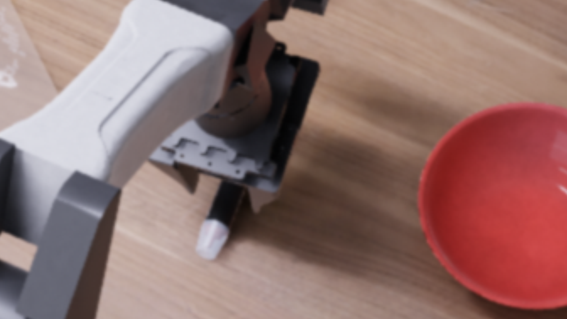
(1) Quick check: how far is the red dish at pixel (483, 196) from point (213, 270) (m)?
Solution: 0.2 m
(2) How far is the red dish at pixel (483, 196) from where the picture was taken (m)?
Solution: 1.4 m
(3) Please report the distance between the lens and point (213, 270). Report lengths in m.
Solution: 1.4 m
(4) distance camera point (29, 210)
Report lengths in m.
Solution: 1.0 m
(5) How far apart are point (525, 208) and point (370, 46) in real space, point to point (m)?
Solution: 0.2 m
